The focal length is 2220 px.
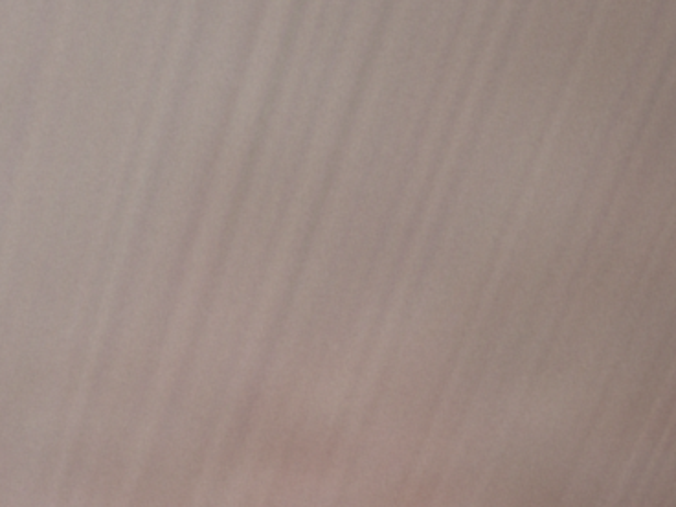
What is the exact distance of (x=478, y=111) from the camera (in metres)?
3.770

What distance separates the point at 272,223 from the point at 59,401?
1.624 feet

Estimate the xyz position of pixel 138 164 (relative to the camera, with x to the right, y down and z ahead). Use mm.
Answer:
(-324, -145, 3615)

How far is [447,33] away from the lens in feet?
11.969

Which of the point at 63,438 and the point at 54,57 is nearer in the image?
the point at 54,57

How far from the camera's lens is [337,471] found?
420.7cm

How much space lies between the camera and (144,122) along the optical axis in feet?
11.700

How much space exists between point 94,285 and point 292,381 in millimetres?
468

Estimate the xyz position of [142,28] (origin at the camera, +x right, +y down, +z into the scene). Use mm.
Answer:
(-303, -349, 3455)

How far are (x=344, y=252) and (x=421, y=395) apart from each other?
1.360 ft

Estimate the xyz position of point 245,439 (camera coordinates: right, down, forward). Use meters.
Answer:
(-0.170, 0.342, 4.079)

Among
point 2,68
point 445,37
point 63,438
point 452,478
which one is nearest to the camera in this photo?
point 2,68

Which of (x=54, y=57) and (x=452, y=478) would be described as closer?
(x=54, y=57)

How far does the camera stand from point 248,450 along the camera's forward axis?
409.9cm

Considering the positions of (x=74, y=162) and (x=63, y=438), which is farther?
(x=63, y=438)

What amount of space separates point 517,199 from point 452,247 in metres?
0.142

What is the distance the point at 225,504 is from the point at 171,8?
1.113 metres

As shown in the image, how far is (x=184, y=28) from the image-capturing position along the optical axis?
3480mm

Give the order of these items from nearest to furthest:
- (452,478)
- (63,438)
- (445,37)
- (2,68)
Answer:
(2,68) → (445,37) → (63,438) → (452,478)

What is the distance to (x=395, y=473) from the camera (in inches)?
167.77

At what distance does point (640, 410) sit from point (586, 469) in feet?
0.549

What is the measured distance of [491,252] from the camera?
398.3 centimetres

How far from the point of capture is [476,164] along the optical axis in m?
3.843
